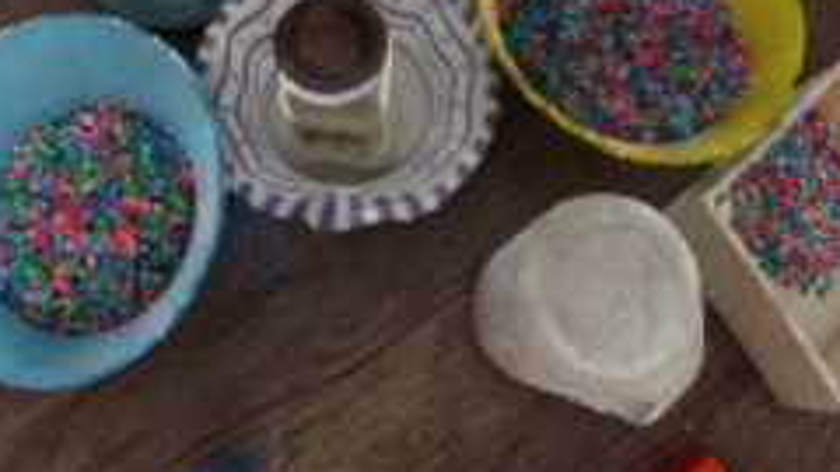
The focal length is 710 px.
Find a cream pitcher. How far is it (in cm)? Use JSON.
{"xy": [561, 298], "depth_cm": 24.9}
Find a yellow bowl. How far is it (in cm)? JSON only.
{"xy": [680, 43], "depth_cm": 34.1}
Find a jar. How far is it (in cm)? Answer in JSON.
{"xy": [341, 134], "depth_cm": 30.1}
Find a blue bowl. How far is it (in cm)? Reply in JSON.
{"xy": [29, 141], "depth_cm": 34.5}
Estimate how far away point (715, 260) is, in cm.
31.6
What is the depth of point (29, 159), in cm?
34.6
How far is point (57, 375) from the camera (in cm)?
28.4
